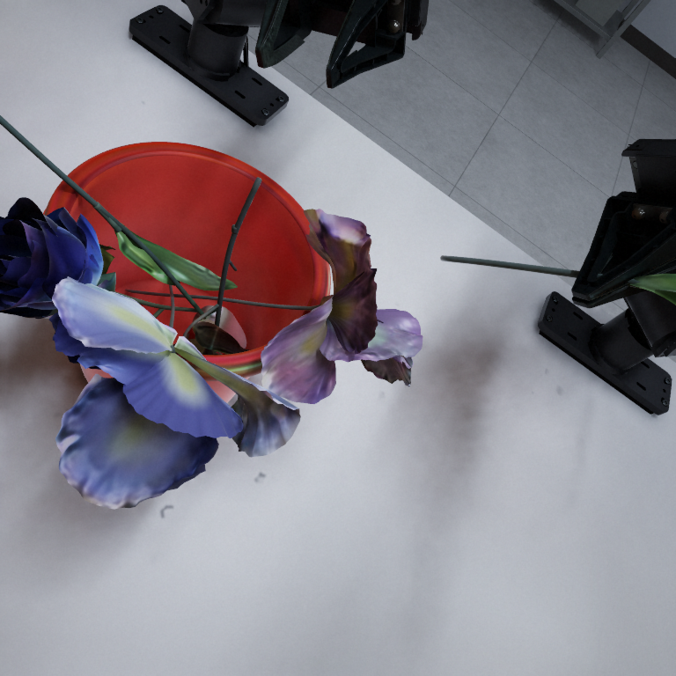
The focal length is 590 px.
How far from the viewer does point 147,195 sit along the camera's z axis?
462 mm

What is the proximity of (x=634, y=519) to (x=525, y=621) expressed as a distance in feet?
0.664

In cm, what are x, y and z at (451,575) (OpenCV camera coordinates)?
(10.4, 21.7, 53.5)

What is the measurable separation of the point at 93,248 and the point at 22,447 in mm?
213

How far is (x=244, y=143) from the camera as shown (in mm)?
701

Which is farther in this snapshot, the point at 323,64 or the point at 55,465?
the point at 323,64

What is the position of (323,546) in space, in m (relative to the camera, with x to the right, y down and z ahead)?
(-0.012, 0.178, 0.502)

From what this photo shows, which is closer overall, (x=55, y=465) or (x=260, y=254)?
(x=55, y=465)

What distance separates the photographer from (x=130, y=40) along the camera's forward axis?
710mm

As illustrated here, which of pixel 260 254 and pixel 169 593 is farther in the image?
pixel 260 254

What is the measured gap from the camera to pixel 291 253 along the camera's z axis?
47.1 cm

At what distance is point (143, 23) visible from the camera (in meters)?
0.706

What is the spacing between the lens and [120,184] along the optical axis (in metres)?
0.433

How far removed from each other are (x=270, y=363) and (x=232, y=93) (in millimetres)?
476

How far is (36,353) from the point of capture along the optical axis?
0.485m

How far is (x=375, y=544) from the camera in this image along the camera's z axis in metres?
0.521

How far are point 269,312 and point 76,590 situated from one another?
0.840ft

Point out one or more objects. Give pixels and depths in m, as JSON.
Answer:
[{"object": "blue purple iris", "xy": [157, 403], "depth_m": 0.286}]
